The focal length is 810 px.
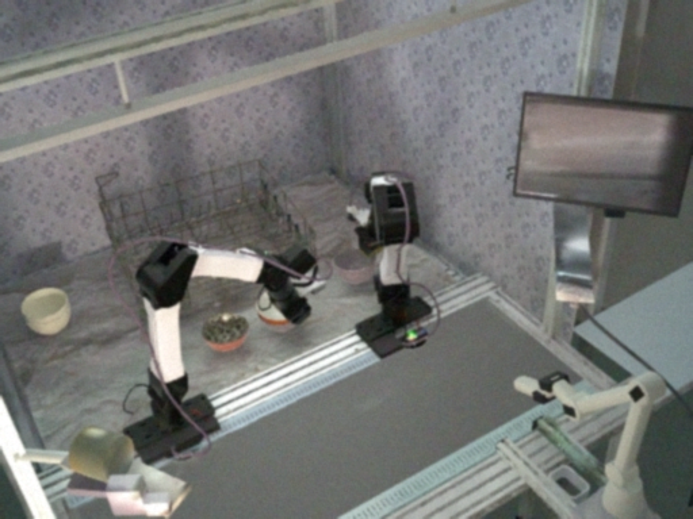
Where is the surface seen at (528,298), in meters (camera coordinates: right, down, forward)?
(0.465, 0.099, 2.070)

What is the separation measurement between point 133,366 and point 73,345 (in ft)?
0.628

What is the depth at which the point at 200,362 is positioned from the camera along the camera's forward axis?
1989 mm

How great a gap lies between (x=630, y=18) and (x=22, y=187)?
1.575 m

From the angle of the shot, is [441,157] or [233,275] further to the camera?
[441,157]

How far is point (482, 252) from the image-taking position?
218.1cm

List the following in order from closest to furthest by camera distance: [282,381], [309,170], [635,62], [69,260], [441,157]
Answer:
[635,62] < [282,381] < [441,157] < [69,260] < [309,170]

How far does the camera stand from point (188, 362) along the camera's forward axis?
1.991 m

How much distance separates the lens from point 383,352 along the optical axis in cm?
196.4

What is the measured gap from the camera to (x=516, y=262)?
2063 millimetres

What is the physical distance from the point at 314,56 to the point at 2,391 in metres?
1.279

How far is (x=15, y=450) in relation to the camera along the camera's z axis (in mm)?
1294

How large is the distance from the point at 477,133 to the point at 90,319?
1.116 m

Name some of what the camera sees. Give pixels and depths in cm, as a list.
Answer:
- cream bowl (38, 307): 211.0 cm
- floral bowl (215, 331): 204.0 cm
- metal wire dish rack (265, 203): 248.6 cm

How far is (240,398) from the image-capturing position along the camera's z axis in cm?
190.1

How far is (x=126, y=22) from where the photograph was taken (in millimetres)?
2113

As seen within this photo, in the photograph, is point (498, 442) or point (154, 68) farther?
point (154, 68)

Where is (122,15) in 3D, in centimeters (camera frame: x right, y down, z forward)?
(-58.0, -63.3, 209.8)
